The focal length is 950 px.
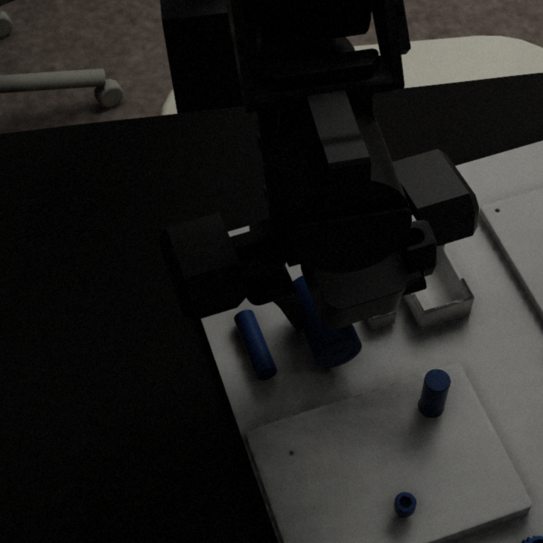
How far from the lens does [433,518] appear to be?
22.63 inches

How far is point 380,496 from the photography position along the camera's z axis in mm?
584

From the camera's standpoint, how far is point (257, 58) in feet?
1.614

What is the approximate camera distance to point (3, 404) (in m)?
0.652

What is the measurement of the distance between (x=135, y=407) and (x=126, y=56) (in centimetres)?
143.0

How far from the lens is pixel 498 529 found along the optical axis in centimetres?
58.4

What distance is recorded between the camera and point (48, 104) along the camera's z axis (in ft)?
6.197

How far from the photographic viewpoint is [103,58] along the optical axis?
6.425ft

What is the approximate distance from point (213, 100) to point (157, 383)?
396 millimetres

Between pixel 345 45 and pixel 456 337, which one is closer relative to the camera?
pixel 345 45

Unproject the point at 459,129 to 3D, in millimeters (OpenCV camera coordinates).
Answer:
(153, -116, 779)

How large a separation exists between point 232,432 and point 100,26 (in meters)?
1.552

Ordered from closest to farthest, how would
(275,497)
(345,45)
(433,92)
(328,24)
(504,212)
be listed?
(328,24), (345,45), (275,497), (504,212), (433,92)

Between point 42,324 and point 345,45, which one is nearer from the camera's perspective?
point 345,45

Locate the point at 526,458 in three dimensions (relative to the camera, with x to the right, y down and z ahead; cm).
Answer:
(16.2, 11.9, 60.9)

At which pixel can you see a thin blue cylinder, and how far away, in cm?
[267,365], 63.7 cm

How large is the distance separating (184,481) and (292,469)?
0.073 m

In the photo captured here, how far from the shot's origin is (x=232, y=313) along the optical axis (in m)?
0.678
